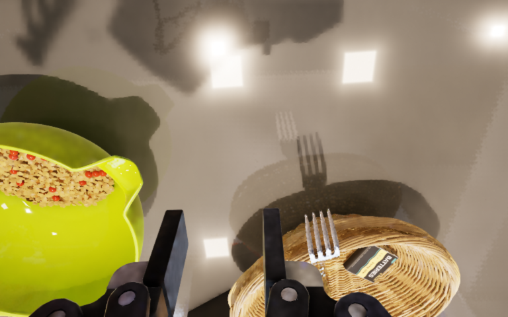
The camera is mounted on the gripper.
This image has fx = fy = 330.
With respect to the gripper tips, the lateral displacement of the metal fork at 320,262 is 67 millimetres right.
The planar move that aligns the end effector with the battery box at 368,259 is 134 millimetres right and 179 millimetres down.
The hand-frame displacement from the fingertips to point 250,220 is 7 millimetres right, 156 millimetres down and 178 millimetres forward.
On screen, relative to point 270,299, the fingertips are higher.
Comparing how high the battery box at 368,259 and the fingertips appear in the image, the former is lower.
